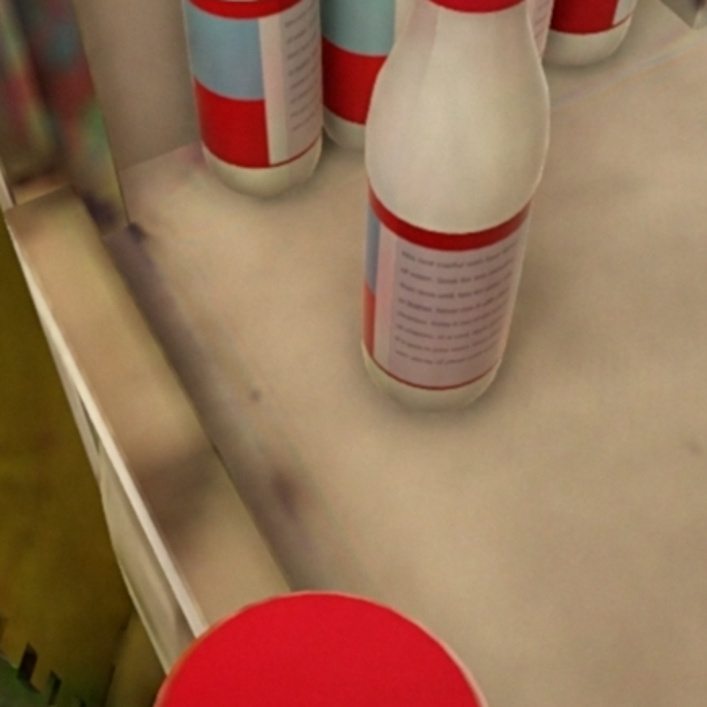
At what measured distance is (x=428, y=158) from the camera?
235mm

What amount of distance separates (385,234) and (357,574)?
92mm

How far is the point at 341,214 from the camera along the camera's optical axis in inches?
14.34

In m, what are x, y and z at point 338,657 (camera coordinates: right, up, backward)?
(-0.001, -0.022, -0.081)

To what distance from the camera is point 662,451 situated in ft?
1.039

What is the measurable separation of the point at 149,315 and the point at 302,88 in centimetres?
8.3

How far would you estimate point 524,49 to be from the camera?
8.86 inches

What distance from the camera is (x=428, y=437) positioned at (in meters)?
0.318

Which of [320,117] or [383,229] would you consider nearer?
[383,229]

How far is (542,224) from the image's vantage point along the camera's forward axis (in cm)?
36.2

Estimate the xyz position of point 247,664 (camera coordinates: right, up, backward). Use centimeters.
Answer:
(-0.8, -2.2, -8.0)

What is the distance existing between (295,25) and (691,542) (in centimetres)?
17.6

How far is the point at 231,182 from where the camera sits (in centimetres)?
36.1

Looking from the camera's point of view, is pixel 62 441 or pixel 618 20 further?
pixel 62 441

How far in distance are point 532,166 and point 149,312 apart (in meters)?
0.144

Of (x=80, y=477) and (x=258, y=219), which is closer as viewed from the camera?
(x=258, y=219)

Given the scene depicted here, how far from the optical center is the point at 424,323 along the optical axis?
281mm
